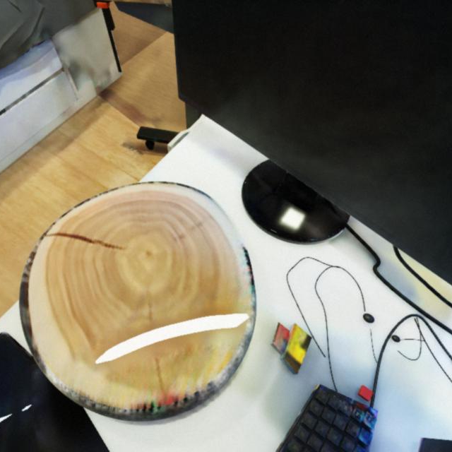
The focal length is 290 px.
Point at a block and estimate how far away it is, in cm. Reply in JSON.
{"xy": [280, 347], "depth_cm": 43.0}
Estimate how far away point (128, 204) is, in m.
0.509
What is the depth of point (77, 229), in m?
0.480
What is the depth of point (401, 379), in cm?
41.9
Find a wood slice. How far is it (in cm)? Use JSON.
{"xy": [181, 299], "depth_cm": 42.1}
